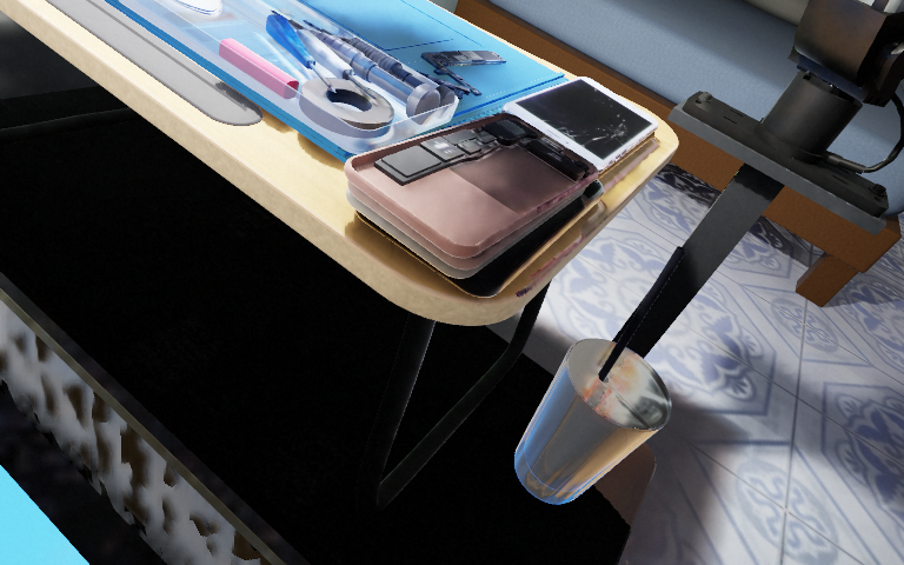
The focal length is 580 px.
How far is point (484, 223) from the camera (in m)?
0.238
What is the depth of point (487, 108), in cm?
39.3
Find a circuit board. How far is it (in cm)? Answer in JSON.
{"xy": [437, 57], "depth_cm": 42.7}
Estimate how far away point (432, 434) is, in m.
0.497
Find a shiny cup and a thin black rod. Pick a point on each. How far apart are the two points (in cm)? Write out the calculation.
Shiny cup: pixel (593, 416), depth ≈ 41.7 cm
Thin black rod: pixel (632, 328), depth ≈ 41.9 cm
Gap in the image plane ≈ 6.9 cm
Depth gap = 41.9 - 41.7 = 0.2 cm
Distance = sqrt(gap in the image plane^2 + depth gap^2) = sqrt(6.9^2 + 0.2^2) = 6.9 cm
